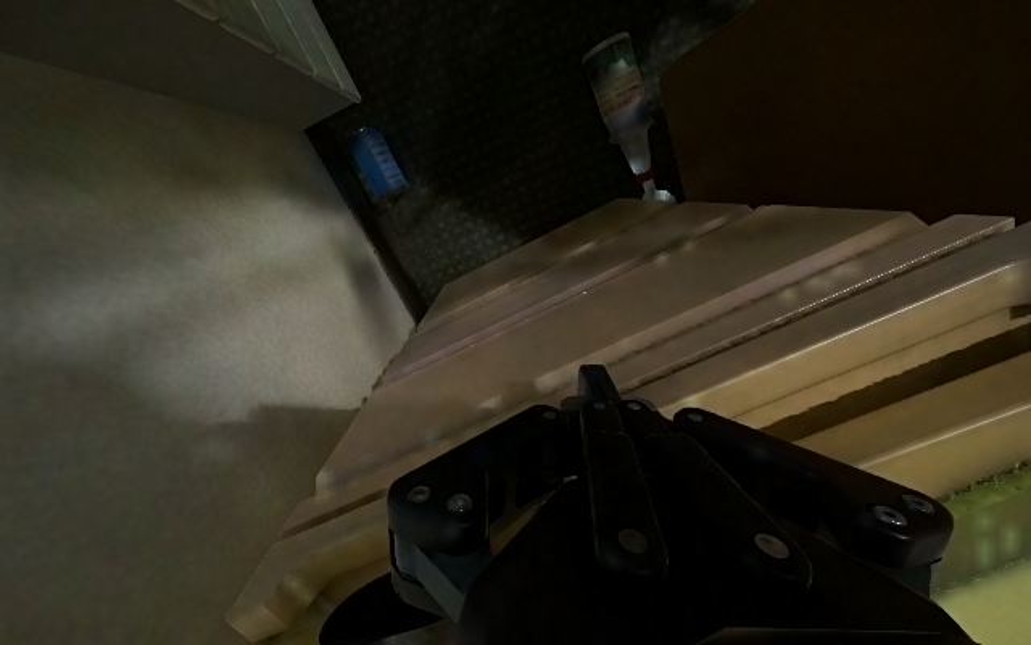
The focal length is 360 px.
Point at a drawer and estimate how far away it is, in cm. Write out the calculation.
Location: (542, 286)
Opposite edges: (391, 363), (730, 203)
Apparent span = √((730 - 391)² + (363 - 203)²) = 375 px
Physical span ≈ 38.6 cm
Depth = focal length × physical span / apparent span = 360 × 38.6 / 375 = 37.1 cm
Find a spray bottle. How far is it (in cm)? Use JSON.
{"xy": [614, 58], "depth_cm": 63.0}
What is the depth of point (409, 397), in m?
0.29
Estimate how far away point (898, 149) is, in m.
0.29
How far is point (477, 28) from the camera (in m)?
0.68
